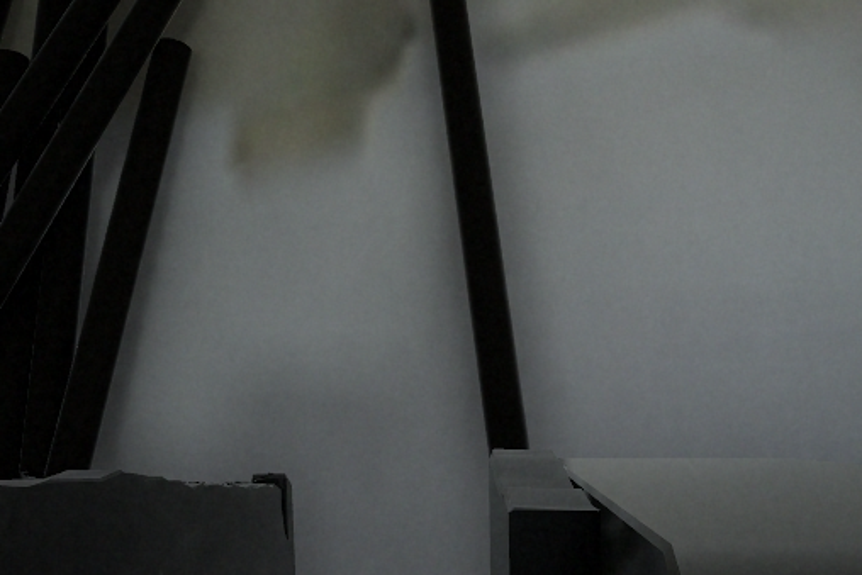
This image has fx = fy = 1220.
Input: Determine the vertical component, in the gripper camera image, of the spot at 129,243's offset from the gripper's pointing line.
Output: Just 1.7 cm up.
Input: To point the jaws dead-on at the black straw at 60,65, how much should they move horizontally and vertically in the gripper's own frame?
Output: Go 4.1 cm to the left and 3.5 cm up.
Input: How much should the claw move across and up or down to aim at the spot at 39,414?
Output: Needs 4.0 cm to the left and 0.1 cm up to point at the spot at 39,414.
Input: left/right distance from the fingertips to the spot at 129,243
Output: Roughly 3.2 cm to the left.
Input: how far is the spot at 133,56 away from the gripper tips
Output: My estimate: 6.9 cm.
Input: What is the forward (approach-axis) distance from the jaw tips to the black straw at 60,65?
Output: It's 4.7 cm.
